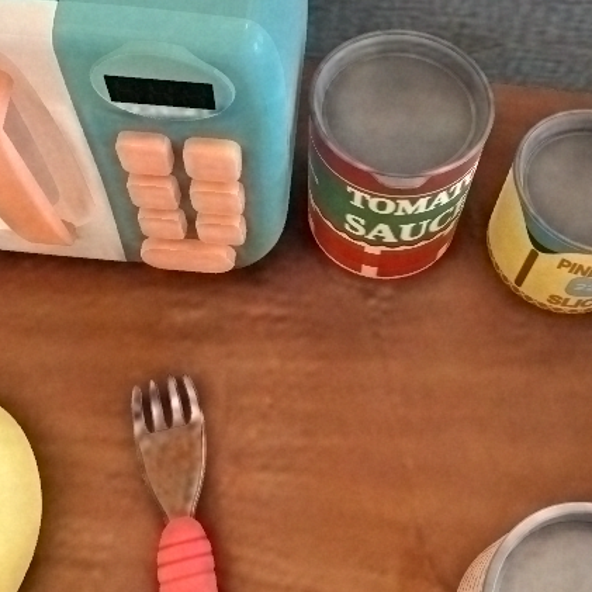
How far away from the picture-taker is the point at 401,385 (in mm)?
324

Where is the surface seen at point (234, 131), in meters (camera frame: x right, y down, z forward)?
(-0.018, -0.049, 0.242)

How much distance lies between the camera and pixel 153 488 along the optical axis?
1.003 feet

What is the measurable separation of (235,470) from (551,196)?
6.17 inches

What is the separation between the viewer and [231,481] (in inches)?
12.24

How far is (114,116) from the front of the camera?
0.242 meters

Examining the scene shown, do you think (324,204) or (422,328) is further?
(422,328)

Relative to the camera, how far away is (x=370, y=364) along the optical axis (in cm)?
32.8

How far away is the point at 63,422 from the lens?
32.1 cm

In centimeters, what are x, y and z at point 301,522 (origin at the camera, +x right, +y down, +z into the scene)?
(0.2, 8.0, 30.5)

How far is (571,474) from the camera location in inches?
12.20

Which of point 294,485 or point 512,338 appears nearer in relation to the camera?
point 294,485

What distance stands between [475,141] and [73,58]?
0.135 m

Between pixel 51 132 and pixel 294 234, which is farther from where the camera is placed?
pixel 294 234

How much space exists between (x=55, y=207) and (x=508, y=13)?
0.212 meters

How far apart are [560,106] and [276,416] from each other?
200 mm

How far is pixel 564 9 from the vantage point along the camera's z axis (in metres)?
0.345

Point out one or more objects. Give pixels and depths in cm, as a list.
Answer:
- yellow pineapple can [557, 286]: 31.5 cm
- tomato sauce can [349, 211]: 30.0 cm
